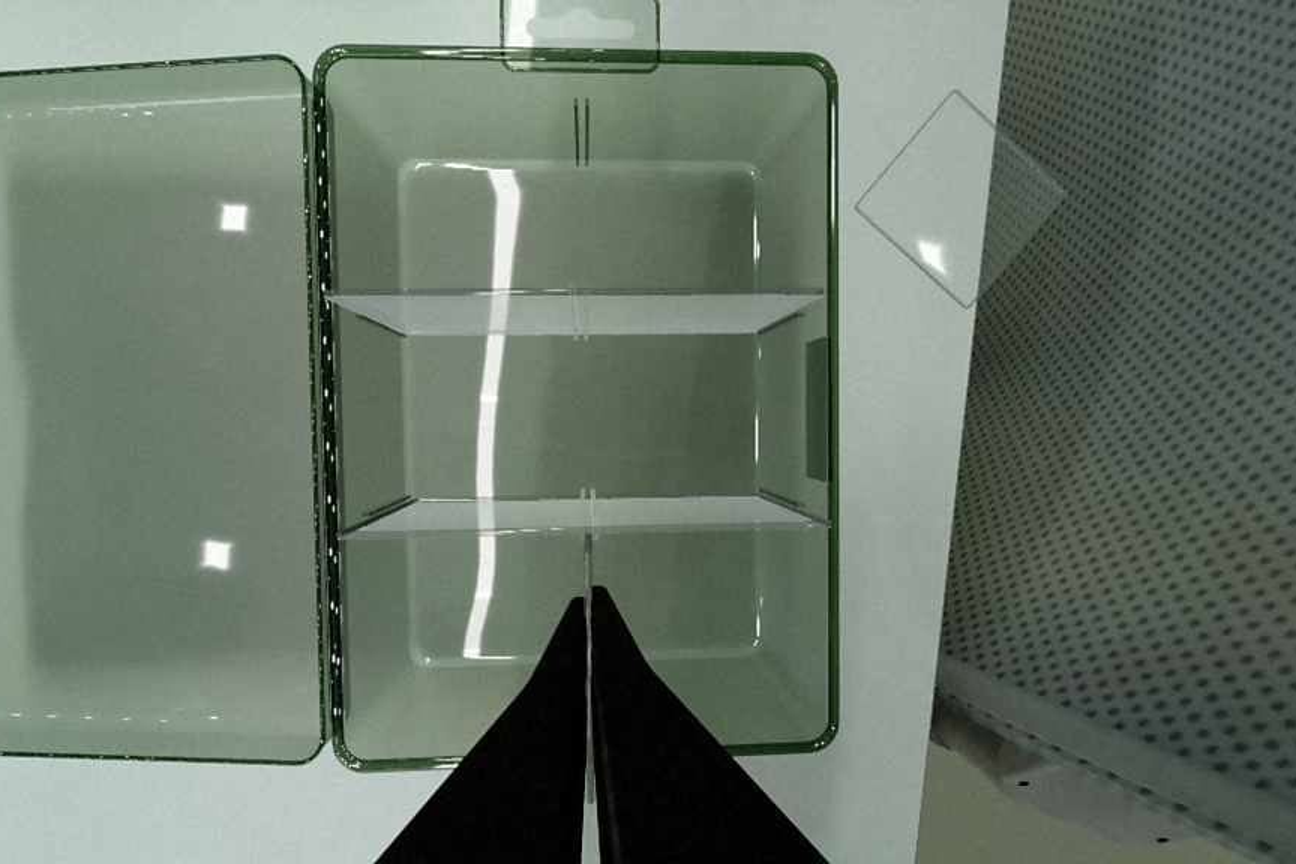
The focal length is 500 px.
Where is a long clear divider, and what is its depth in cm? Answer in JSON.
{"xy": [752, 512], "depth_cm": 13.3}
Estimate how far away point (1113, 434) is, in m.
0.199
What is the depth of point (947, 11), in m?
0.164
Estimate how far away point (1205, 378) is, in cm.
18.1
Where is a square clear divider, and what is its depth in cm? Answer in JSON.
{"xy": [947, 192], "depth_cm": 16.3}
